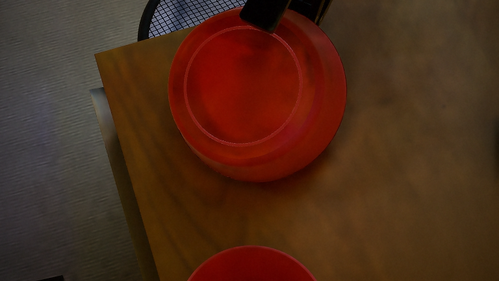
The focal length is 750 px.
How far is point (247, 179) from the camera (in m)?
0.494
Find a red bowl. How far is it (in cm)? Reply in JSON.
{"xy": [262, 131], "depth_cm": 45.3}
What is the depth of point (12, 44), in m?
1.437
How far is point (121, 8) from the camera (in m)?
1.473
